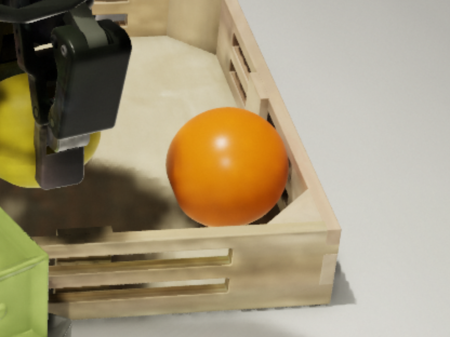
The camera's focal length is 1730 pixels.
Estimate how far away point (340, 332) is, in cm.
96.2
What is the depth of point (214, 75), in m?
1.168
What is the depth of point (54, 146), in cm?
77.9
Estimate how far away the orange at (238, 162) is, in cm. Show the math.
Real size ≈ 7.0 cm
Endpoints: (172, 189), (284, 144)
Apparent size = √((284 - 172)² + (189 - 144)²) = 121 px
Depth = focal length · real size / apparent size = 1730 · 7.0 / 121 = 100.1 cm
